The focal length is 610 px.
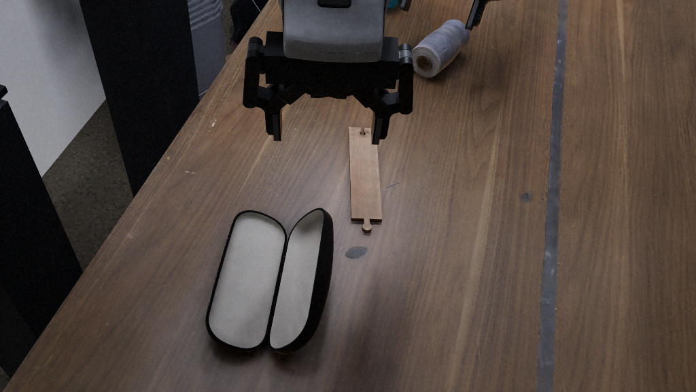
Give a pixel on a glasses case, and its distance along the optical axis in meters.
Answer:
(239, 271), 0.635 meters

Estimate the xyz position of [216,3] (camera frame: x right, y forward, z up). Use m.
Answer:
(-0.375, 1.739, 0.549)

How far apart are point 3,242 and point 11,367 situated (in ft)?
1.41

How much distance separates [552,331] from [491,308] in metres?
0.07

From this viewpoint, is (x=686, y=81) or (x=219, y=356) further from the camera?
(x=686, y=81)

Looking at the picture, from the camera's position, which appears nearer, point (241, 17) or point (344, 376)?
point (344, 376)

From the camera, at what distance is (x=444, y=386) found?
590 mm

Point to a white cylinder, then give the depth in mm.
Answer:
(435,51), 850 mm

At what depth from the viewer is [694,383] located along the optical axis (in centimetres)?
61.7

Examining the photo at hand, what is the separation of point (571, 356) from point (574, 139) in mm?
330

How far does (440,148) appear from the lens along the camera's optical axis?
0.80m

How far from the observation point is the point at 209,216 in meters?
0.69

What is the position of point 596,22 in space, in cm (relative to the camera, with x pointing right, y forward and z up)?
(41.7, 102.5, 29.2)

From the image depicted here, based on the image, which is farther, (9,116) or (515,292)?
(9,116)

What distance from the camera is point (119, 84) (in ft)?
4.07

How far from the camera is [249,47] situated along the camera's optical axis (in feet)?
1.62

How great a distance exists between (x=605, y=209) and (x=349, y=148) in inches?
12.88

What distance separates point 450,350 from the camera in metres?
0.61

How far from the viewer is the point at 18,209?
86.2 cm
